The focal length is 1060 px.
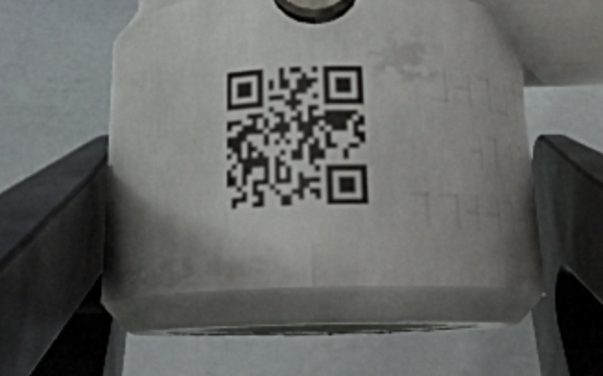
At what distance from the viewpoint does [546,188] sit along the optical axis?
0.334 ft

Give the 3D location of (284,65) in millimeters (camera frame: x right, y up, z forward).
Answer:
(-1, 9, 81)

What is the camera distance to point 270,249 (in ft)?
0.259

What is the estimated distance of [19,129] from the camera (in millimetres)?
277

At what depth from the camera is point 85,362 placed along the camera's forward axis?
96mm

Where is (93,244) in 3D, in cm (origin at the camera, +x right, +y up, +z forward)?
(-1.7, -0.5, 9.0)

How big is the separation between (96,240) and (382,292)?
2.6 cm

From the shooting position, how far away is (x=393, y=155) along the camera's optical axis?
8.1cm

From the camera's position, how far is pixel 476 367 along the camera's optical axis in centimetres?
21.5

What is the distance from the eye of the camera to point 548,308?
0.102m

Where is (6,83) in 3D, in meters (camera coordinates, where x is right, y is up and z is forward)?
(-0.082, 0.029, 0.292)

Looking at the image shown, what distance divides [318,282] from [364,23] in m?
0.020

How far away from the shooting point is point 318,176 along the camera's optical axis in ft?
0.261

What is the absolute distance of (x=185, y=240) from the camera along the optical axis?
82mm
